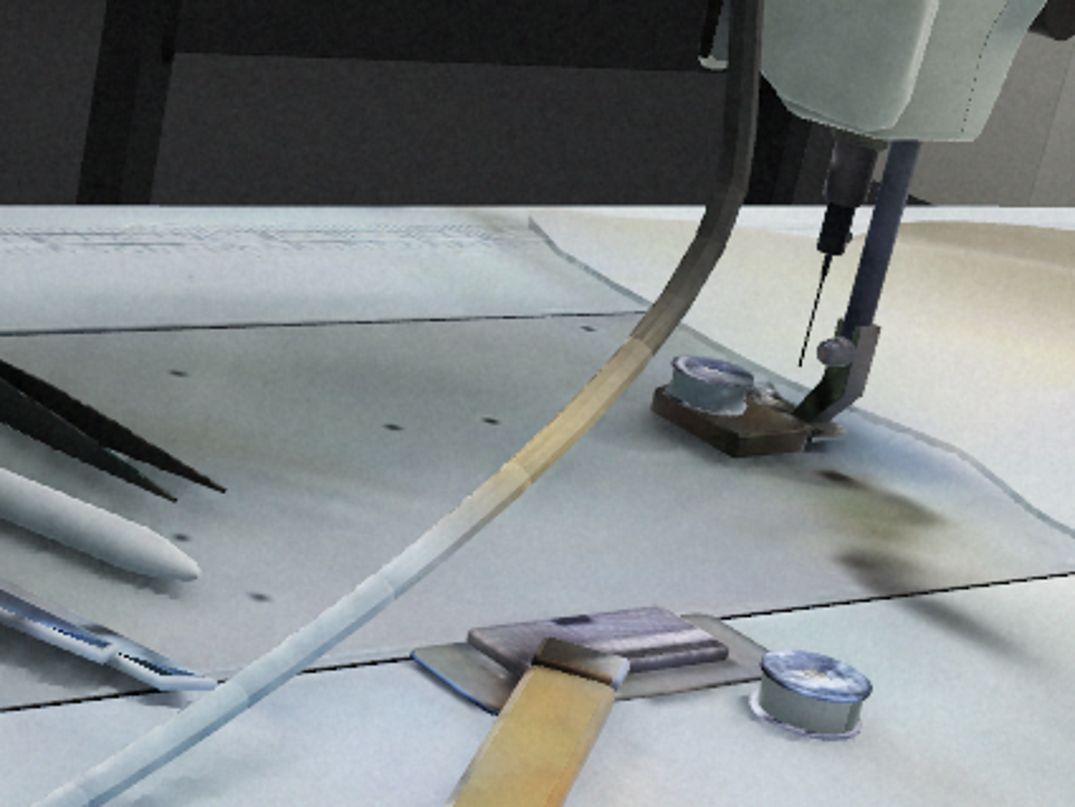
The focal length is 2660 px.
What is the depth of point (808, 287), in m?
0.774
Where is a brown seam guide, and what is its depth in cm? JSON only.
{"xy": [749, 441], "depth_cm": 64.1}
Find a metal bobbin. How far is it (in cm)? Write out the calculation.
Pixel: (787, 691)
Endpoints: (761, 682), (861, 707)
Size in pixels = √((861 - 761)² + (707 - 682)²) = 103 px
True size ≈ 1.9 cm
Distance from the camera = focal length × true size / size in pixels = 2660 × 1.9 / 103 = 49.1 cm
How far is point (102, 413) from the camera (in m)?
0.571
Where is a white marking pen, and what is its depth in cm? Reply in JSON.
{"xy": [3, 499], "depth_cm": 52.1}
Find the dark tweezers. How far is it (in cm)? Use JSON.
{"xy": [24, 398], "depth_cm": 57.0}
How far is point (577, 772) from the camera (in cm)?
45.7
